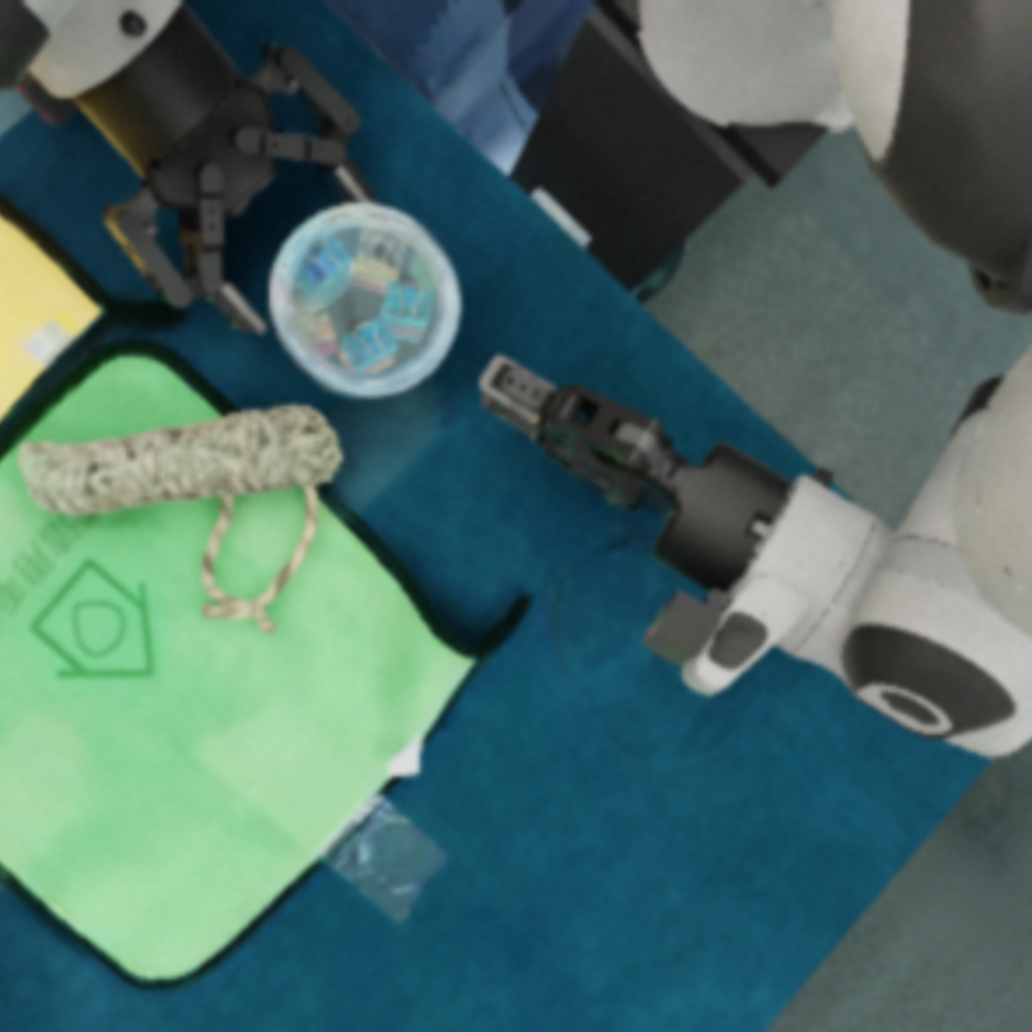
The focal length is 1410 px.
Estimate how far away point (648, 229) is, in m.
1.060
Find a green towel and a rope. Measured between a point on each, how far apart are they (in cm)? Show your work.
Green towel: at (29, 676), depth ≈ 81.9 cm
Rope: at (253, 463), depth ≈ 79.5 cm
Difference across the image ≈ 18.0 cm
Depth difference = 81.9 - 79.5 = 2.4 cm
Distance = √(difference across the image² + depth difference²) = √(18.0² + 2.4²) = 18.2 cm
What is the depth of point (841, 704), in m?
0.915
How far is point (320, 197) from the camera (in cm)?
84.4
